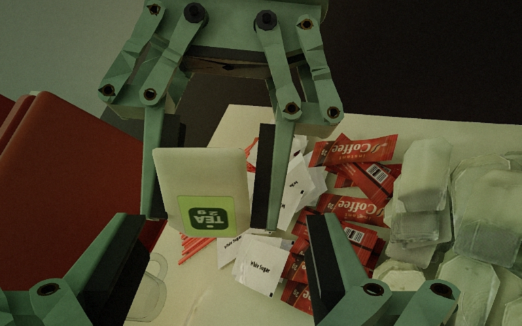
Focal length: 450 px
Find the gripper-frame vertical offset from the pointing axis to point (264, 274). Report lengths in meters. 0.148 meters down.
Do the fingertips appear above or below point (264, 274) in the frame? Above.
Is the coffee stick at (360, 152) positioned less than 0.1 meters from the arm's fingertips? Nope.
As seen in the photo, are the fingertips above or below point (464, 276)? Above.
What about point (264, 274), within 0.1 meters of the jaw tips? Nope.
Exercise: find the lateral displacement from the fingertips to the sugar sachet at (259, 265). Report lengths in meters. 0.013 meters to the right.
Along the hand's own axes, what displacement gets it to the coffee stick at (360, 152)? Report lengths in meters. 0.104 meters to the right; 0.041 meters down; 0.205 meters forward.
